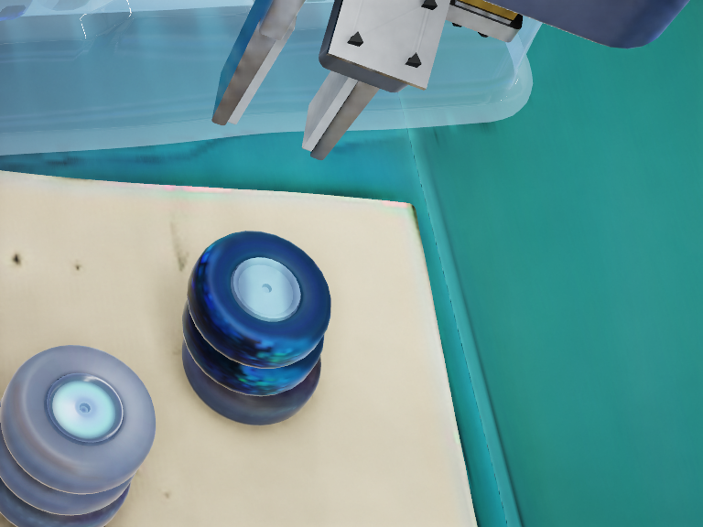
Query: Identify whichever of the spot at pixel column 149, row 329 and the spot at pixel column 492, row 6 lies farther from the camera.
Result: It's the spot at pixel column 149, row 329.
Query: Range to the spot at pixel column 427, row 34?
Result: Approximately 24.5 inches.
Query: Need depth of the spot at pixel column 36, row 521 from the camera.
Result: The depth is 27.4 inches.
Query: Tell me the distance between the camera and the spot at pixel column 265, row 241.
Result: About 29.1 inches from the camera.
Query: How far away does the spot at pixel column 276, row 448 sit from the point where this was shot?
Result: Estimated at 29.7 inches.
